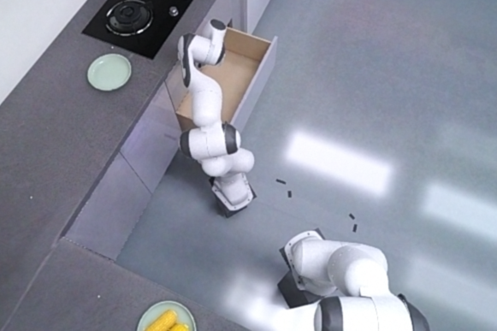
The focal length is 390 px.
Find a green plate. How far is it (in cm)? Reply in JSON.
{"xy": [100, 76], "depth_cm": 179.5}
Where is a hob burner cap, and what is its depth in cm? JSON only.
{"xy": [118, 18], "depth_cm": 188.9}
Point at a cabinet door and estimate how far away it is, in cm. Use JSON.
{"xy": [155, 156], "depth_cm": 210.1}
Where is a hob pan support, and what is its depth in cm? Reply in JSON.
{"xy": [103, 19], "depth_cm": 188.5}
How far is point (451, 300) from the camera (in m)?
2.094
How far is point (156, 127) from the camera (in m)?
1.967
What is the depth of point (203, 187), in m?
2.417
